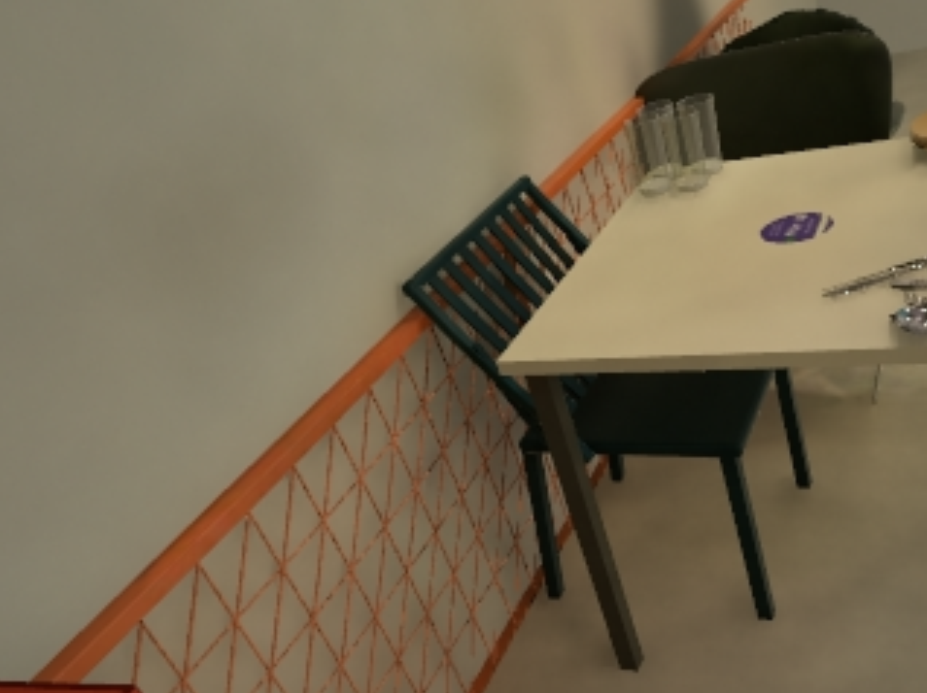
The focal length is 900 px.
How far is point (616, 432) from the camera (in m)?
1.708
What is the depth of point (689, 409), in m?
1.712
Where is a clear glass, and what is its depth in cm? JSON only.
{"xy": [648, 167], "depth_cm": 179.6}
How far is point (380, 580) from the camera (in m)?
1.539
